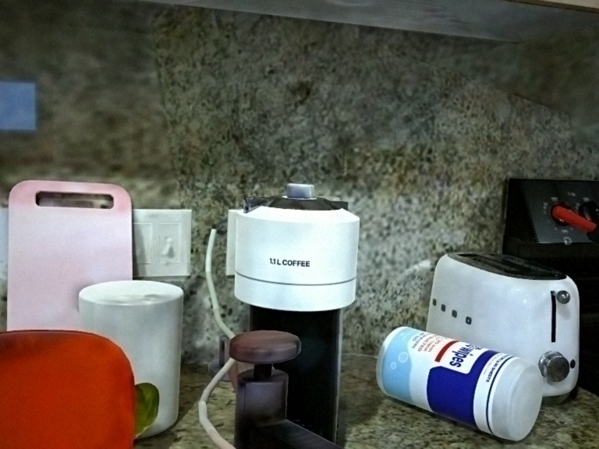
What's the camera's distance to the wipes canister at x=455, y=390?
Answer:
Looks like 84.0 cm.
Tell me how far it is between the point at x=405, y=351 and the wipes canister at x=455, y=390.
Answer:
Around 9.6 cm, point to point.
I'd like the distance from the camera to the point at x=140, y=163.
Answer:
It's roughly 101.3 cm from the lens.
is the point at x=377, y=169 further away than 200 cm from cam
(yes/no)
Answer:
no
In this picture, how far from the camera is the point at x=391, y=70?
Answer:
Close to 113.0 cm.
